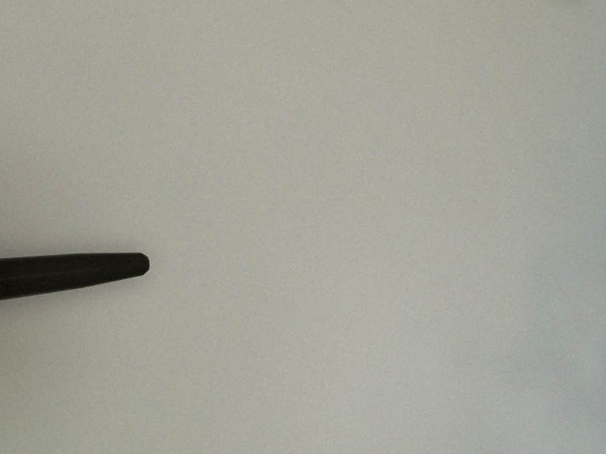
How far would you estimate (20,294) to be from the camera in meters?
0.202

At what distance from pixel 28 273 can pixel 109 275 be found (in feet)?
0.057

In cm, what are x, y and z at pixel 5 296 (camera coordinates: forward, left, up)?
(20.1, 6.2, -1.5)

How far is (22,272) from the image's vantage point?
0.658 feet

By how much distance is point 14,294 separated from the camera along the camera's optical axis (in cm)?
20.1

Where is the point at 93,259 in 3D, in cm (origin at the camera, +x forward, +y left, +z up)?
(20.8, 4.5, -0.7)

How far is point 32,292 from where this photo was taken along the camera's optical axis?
20.3 cm

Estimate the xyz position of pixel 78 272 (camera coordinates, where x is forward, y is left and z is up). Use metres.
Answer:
(0.206, 0.048, -0.010)

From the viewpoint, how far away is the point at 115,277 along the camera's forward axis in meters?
0.211

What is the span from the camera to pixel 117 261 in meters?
0.210

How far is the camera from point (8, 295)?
20.1 centimetres

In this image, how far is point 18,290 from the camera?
0.201 metres

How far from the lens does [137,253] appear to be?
21.4cm
